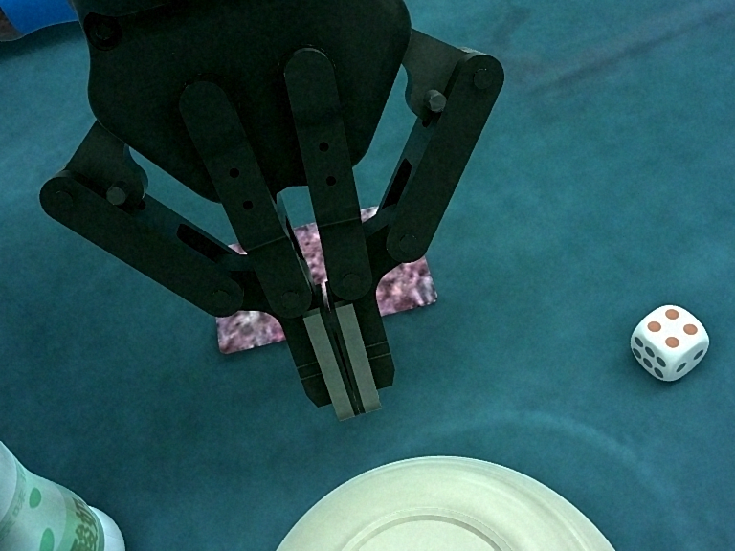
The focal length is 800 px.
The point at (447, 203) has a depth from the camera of 21.5 centimeters.
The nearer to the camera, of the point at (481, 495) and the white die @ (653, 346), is the point at (481, 495).
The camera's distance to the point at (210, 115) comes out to 19.3 centimeters.
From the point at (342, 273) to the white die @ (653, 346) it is 10.5 centimeters.
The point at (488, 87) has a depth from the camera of 20.6 centimeters.
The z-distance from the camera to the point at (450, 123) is 20.8 centimeters.
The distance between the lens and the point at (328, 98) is 19.4 centimeters.
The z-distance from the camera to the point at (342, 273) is 21.9 centimeters.
